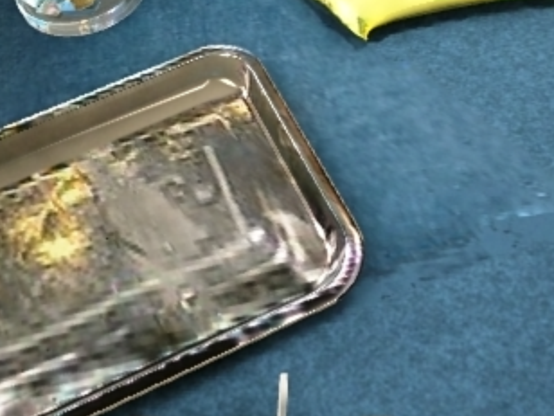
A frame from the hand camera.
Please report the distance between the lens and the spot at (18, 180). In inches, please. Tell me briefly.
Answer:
Relative to the camera, the spot at (18, 180) sits at a depth of 14.0 in.
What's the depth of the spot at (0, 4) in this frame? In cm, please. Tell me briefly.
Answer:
From where the picture was taken, the spot at (0, 4) is about 44.1 cm away.
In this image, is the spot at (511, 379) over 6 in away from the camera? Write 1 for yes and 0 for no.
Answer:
1
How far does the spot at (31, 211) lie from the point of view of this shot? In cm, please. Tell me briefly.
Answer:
From the lens, the spot at (31, 211) is about 34.5 cm away.
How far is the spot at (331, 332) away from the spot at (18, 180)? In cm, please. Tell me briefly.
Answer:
The spot at (331, 332) and the spot at (18, 180) are 21.4 cm apart.
